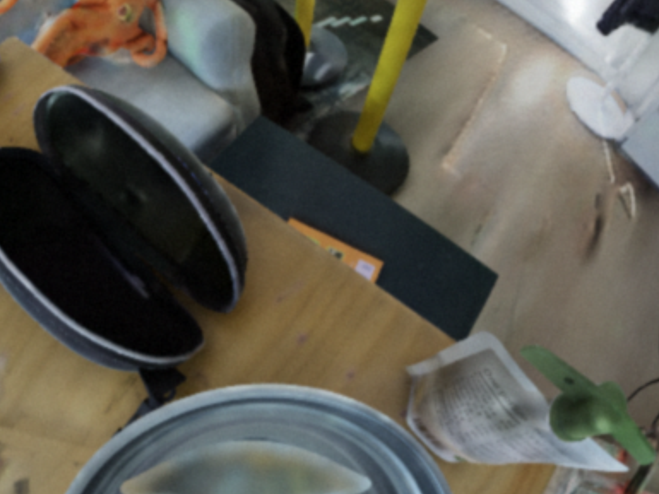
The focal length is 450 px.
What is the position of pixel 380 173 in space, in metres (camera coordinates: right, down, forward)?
(0.159, -0.222, 1.360)

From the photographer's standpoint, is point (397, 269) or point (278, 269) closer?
point (278, 269)

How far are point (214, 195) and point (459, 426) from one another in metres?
0.138

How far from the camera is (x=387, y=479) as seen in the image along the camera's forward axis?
0.378 ft

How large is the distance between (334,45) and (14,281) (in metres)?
1.616

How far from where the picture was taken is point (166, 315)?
0.699 ft

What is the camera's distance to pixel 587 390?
0.106 metres

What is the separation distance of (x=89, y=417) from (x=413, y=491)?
0.166 m

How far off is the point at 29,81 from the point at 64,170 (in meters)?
0.103

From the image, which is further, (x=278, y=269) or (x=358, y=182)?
(x=358, y=182)

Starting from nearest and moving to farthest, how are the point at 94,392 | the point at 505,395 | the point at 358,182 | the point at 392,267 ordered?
1. the point at 505,395
2. the point at 94,392
3. the point at 392,267
4. the point at 358,182

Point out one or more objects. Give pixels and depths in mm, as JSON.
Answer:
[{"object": "barrier post", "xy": [365, 152], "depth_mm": 1350}, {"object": "black case", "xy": [36, 243], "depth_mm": 207}, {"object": "metal spoon", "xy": [288, 486], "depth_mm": 39}]

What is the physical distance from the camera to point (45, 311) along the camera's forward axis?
151 mm

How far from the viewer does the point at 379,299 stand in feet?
0.797

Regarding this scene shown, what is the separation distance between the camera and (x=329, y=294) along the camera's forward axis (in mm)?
239

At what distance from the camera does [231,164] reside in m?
0.877

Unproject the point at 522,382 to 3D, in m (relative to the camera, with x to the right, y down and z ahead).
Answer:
(0.061, 0.042, 0.129)

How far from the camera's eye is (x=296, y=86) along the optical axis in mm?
1209
